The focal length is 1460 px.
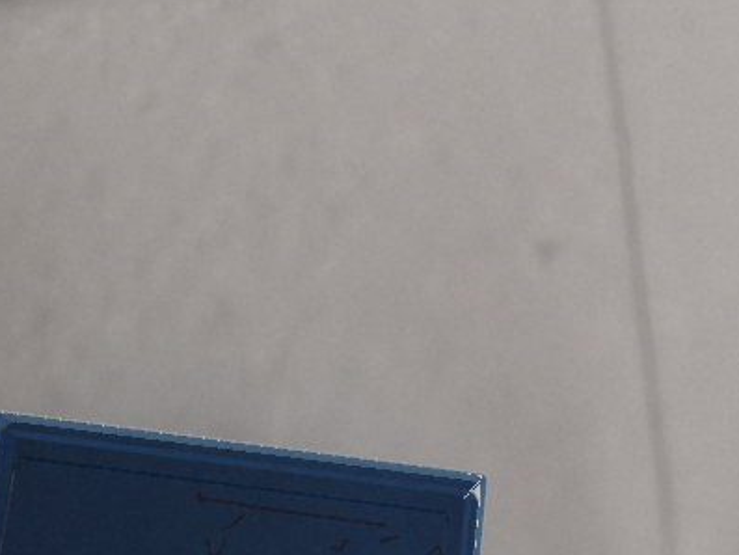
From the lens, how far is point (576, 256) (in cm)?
15.6

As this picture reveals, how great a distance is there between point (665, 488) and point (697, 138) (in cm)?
3.8

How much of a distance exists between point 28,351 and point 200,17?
1.64 inches

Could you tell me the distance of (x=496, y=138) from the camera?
159 mm

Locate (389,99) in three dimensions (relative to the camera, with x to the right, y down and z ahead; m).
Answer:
(0.002, -0.020, 0.160)

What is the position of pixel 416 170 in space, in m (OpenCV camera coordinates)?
(0.005, -0.012, 0.158)

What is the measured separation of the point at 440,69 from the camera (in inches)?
6.33

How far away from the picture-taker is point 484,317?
0.506 ft

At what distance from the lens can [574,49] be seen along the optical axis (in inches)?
6.38

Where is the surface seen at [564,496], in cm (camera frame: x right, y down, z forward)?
(2.0, 2.2, 15.0)

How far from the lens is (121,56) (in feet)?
0.52

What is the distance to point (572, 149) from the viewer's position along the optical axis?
0.522 feet

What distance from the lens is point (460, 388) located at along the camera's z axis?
0.15 m

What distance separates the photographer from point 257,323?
153 millimetres
